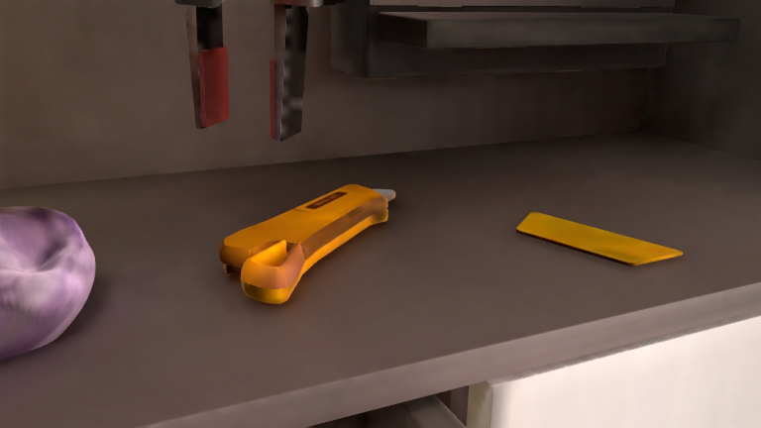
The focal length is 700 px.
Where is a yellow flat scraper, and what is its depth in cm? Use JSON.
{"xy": [639, 253], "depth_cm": 40.9}
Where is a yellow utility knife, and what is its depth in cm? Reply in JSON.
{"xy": [289, 254], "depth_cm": 35.0}
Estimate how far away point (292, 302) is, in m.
0.343
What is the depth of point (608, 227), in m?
0.460
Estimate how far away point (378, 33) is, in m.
0.521
